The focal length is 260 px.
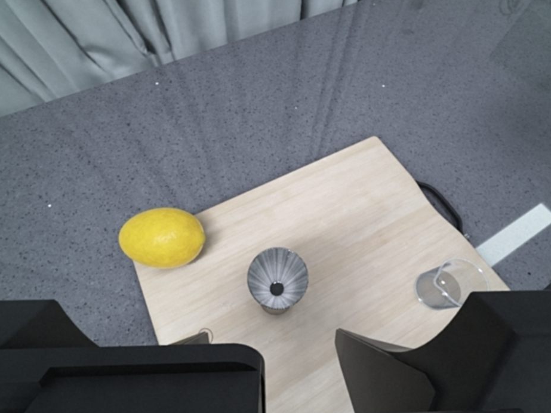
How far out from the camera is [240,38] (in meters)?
0.544

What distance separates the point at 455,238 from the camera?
12.99 inches

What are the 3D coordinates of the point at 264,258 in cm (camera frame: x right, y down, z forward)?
(-0.8, 4.1, 21.1)

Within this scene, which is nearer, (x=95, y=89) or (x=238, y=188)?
(x=238, y=188)

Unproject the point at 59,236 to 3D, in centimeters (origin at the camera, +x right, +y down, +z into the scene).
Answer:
(-27.4, 3.9, 34.9)

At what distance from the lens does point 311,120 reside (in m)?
0.440

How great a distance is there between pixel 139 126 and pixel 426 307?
47.8 cm

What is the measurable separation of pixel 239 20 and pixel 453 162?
1.534ft

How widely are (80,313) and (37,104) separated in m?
0.375

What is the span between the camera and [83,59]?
17.41 inches

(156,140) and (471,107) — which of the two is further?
(471,107)

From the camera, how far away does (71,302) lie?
1.028ft

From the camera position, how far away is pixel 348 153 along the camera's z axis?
1.273 feet

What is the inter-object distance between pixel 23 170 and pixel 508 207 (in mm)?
702

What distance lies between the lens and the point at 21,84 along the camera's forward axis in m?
0.428

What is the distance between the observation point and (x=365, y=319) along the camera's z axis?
0.288 meters

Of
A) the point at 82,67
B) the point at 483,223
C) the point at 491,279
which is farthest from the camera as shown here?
the point at 82,67

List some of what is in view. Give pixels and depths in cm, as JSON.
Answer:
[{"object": "silver metal jigger", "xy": [282, 287], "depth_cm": 24.6}, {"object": "clear glass beaker", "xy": [453, 280], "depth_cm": 28.4}, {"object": "yellow lemon", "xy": [177, 235], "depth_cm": 26.4}]
